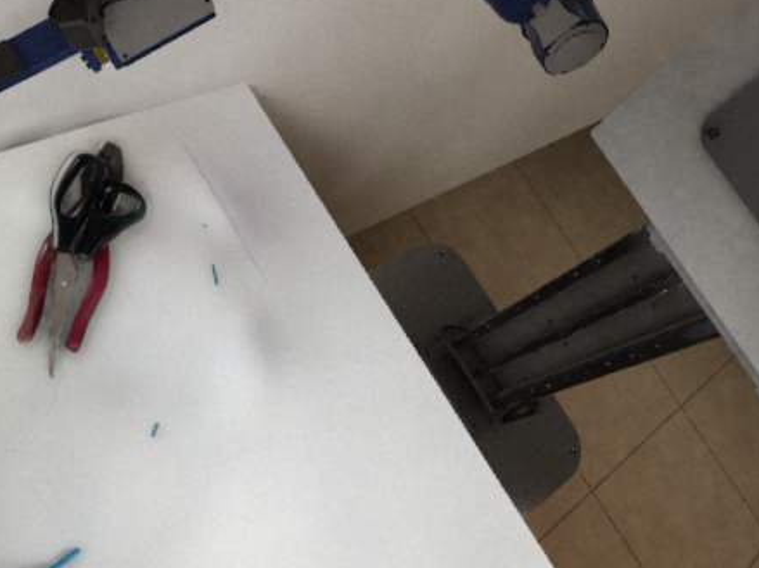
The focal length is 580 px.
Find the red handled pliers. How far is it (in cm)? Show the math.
Position in the image: (31, 327)
Edge pixels: (26, 341), (51, 236)
Size in pixels = √((51 − 26)² + (341 − 236)²) = 108 px
Physical size ≈ 9.6 cm
Distance from the camera = focal length × physical size ÷ size in pixels = 580 × 9.6 ÷ 108 = 51.6 cm
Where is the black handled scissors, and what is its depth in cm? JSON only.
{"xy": [99, 232], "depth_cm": 50.7}
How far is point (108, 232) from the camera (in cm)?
51.0
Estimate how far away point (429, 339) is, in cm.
105.1
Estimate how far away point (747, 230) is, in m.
0.306
